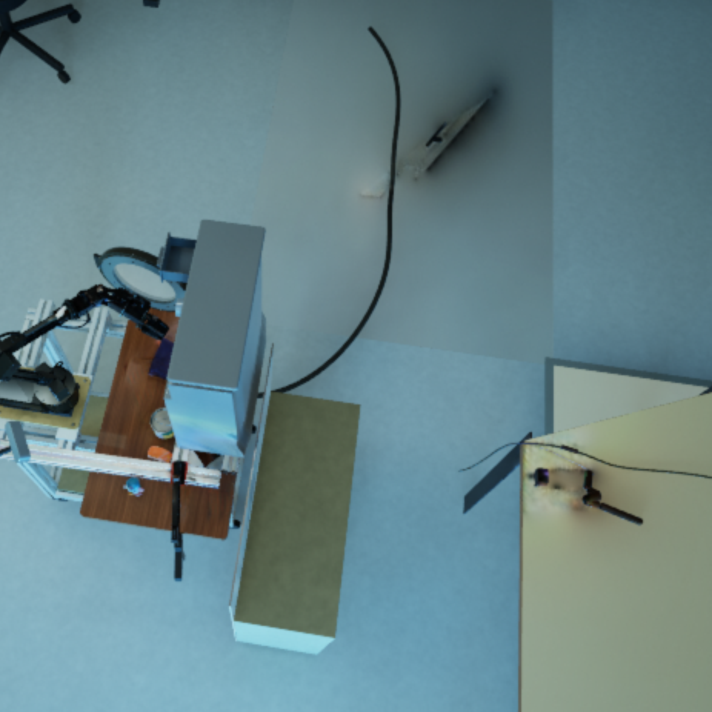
- the long rectangular box @ <302, 580> to the washing machine @ <206, 411> straight line (m): 0.61
- sensor-to-washing machine @ <206, 411> distance (m): 1.65
- sensor-to-long rectangular box distance (m): 1.99
- length estimate for the long rectangular box (m): 0.72
